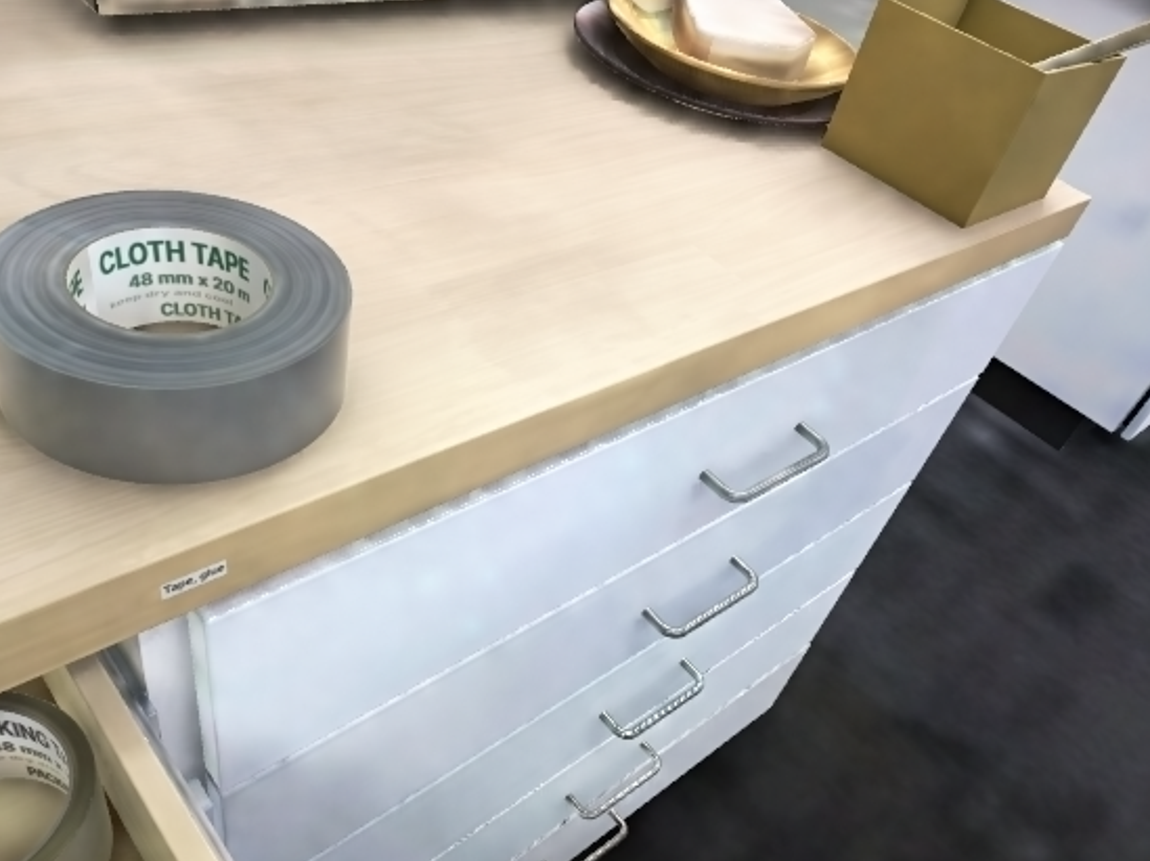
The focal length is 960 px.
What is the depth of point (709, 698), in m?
1.039
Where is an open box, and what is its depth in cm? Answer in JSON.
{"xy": [956, 128], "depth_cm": 65.8}
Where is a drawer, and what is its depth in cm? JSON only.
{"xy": [618, 696], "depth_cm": 81.3}
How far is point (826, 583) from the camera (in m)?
1.051
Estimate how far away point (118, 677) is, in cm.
42.1
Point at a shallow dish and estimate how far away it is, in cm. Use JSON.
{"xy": [755, 91], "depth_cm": 71.5}
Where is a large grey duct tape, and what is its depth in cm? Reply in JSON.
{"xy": [156, 407], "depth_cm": 33.2}
